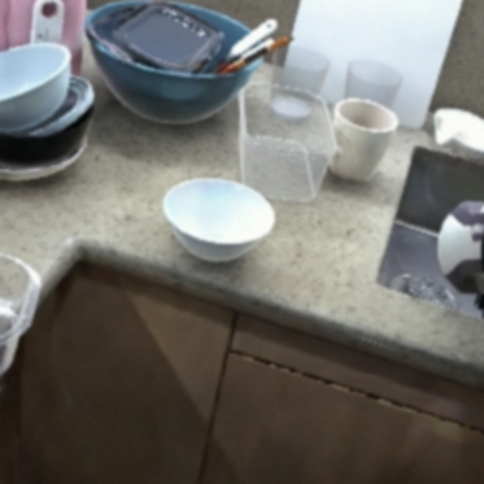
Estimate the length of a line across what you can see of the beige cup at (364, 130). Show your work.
True span ≈ 12.2 cm
Opposite edges: (362, 182), (366, 100)
Span in pixels = √((366 − 362)² + (182 − 100)²) = 82 px
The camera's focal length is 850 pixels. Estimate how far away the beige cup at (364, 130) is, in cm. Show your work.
Depth = focal length × true span ÷ span in pixels = 850 × 12.2 ÷ 82 = 126.5 cm
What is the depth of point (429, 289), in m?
1.26
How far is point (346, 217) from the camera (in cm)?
113.7
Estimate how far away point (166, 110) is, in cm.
119.2
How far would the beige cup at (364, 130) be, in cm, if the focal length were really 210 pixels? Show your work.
Depth = focal length × true span ÷ span in pixels = 210 × 12.2 ÷ 82 = 31.2 cm
